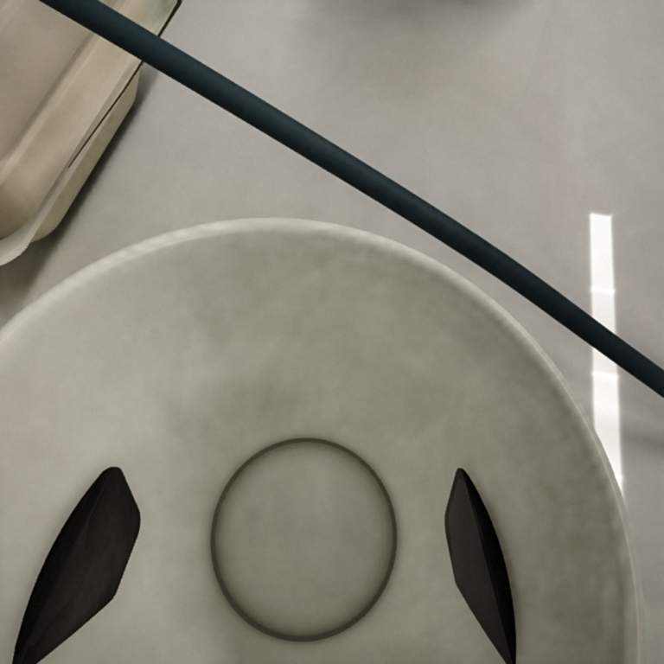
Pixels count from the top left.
**Question:** How far does the dark cable at pixel 240,104 sit from the point at 208,47?
(A) 49.0 cm
(B) 34.1 cm
(C) 23.8 cm
(D) 16.6 cm
**Answer:** D

**Question:** Pick the nearer of the point at 391,58 and the dark cable at pixel 240,104.
(A) the dark cable at pixel 240,104
(B) the point at 391,58
**Answer:** A

**Question:** Quick one: depth of the point at 208,47?
(A) 25.0 cm
(B) 37.5 cm
**Answer:** A

**Question:** Find the depth of the point at 513,616.
(A) 7.0 cm
(B) 13.4 cm
**Answer:** A

